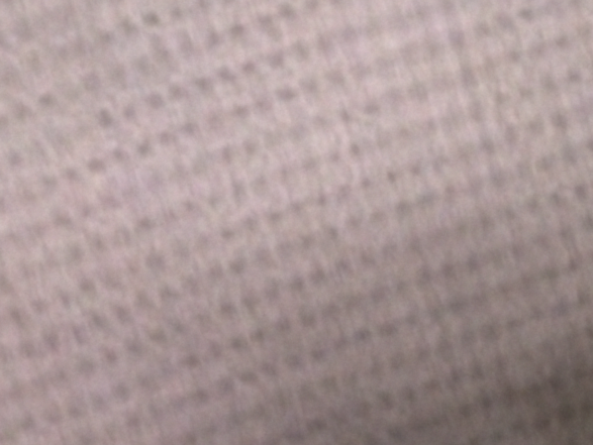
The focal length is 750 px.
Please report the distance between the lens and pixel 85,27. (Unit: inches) ~10.0 in
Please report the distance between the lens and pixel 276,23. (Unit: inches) ~9.7 in
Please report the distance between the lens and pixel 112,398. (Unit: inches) ~10.0 in
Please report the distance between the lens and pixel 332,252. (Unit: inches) ~9.6 in
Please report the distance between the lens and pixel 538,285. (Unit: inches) ~9.2 in
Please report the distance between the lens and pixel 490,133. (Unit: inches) ~9.3 in
